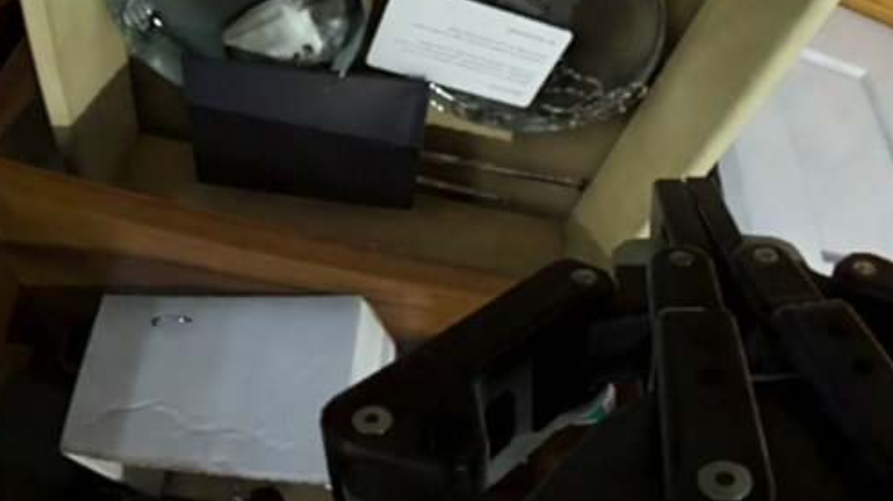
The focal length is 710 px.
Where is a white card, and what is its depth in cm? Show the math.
Pixel: (502, 47)
Edge pixels: (382, 20), (548, 71)
Apparent size = √((548 - 382)² + (71 - 20)²) = 174 px
Physical size ≈ 8.5 cm
Distance = focal length × physical size / apparent size = 710 × 8.5 / 174 = 34.7 cm
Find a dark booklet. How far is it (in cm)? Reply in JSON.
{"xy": [303, 145], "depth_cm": 35.3}
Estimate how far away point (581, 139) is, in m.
0.399
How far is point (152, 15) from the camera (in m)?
0.319
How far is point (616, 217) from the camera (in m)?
0.369
